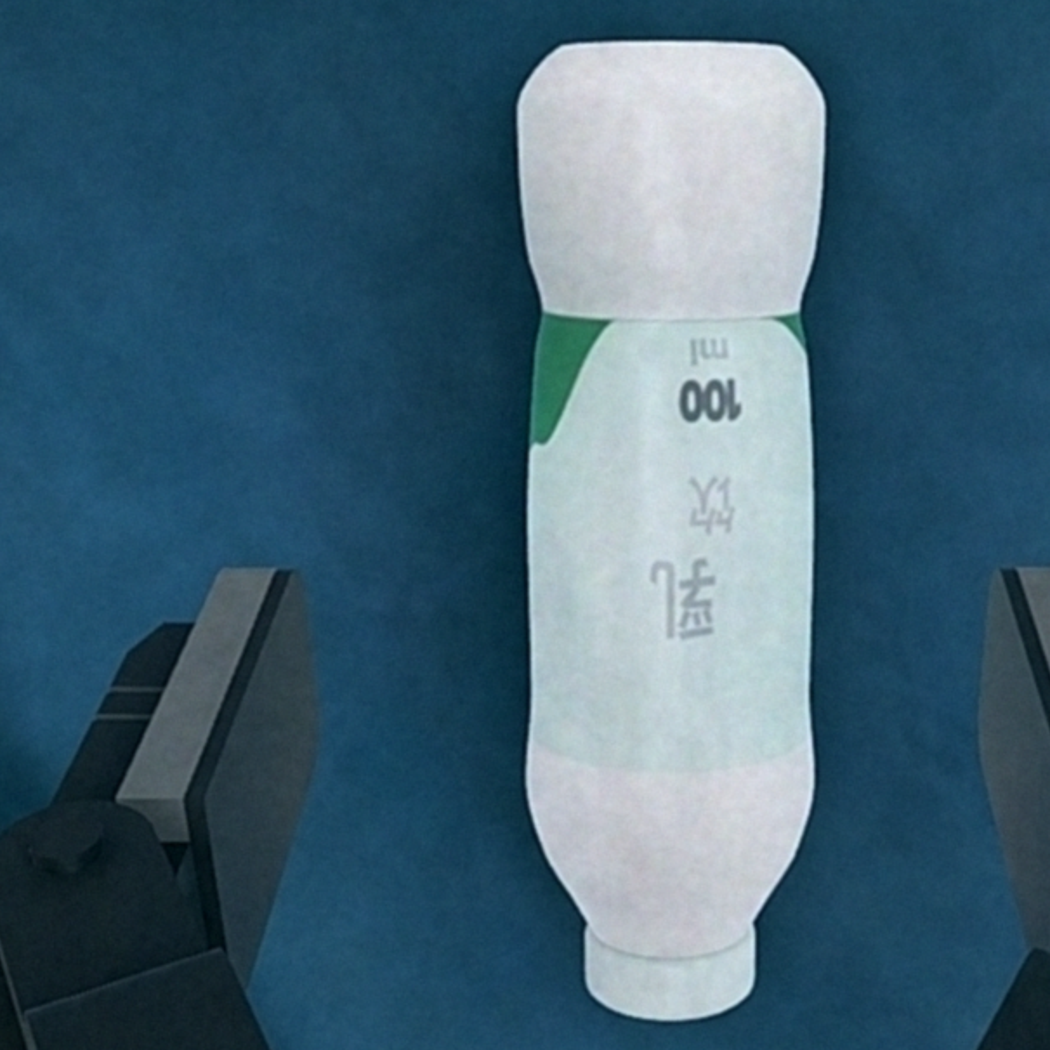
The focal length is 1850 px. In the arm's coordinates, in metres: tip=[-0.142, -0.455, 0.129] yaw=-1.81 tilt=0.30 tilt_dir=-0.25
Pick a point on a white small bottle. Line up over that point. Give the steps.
White small bottle: pixel (695, 177)
Going straight down, the gripper lands at: (653, 564)
Error right in the image ≈ 0.004 m
Error up in the image ≈ 0.044 m
Image right, in the arm's axes = (cos(yaw), sin(yaw)) = (cos(-1.81), sin(-1.81)) = (-0.237, -0.972)
Image up, in the arm's axes = (-sin(yaw), cos(yaw)) = (0.972, -0.237)
Move = error right × image right + error up × image up = 0.004 × (-0.237, -0.972) + 0.044 × (0.972, -0.237) = (0.042, -0.014) m
Goal = tip + move = (-0.142, -0.455) + (0.042, -0.014) = (-0.100, -0.469) m
Distance to move = √(0.042² + (-0.014)²) = 0.044 m
Lined up to begin with (within 0.02 m)? 0.044 ≥ 0.02, so no
